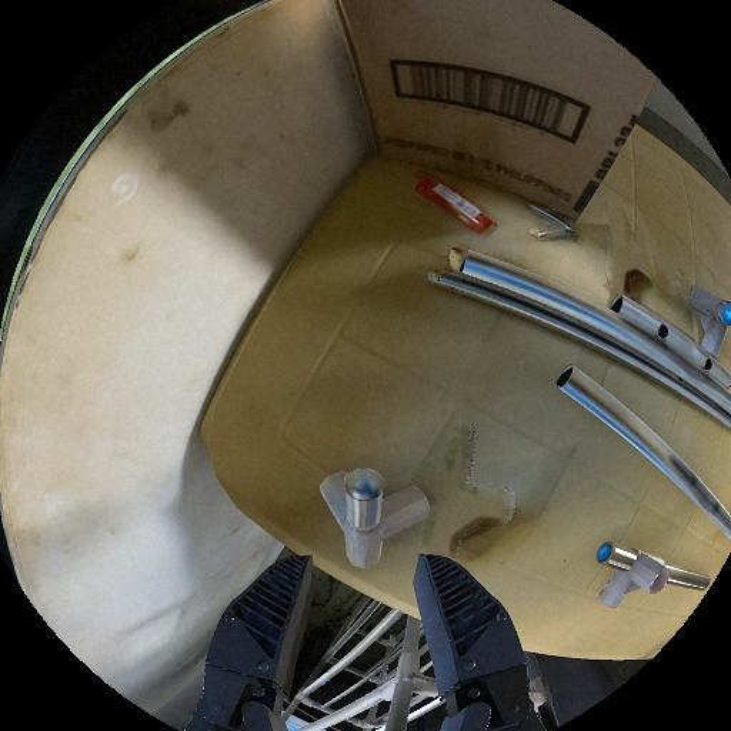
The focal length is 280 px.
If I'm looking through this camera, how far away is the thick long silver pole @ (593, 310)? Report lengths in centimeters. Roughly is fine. roughly 17 cm
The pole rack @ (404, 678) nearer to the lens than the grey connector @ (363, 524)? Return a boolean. false
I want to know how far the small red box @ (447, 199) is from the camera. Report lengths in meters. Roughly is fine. roughly 0.22 m
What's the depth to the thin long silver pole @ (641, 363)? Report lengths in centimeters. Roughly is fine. roughly 16 cm
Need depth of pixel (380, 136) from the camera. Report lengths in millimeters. roughly 219 mm
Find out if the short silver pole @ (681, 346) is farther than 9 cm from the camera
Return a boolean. true
